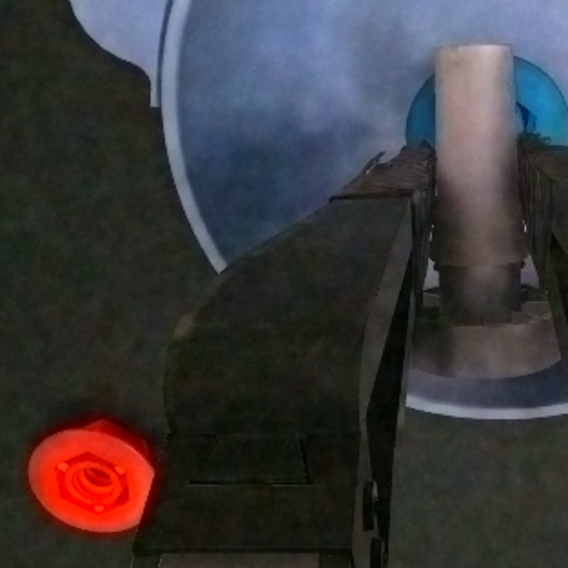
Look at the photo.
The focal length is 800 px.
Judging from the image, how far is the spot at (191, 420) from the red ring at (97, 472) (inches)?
Roughly 7.2 inches.
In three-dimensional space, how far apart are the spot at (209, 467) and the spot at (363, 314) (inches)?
About 0.8 inches apart.
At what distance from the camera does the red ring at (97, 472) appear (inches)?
Estimated at 10.0 inches.
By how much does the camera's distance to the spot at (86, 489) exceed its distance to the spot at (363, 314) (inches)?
By about 6.5 inches.
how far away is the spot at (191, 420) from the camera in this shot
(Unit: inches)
3.2 inches from the camera.
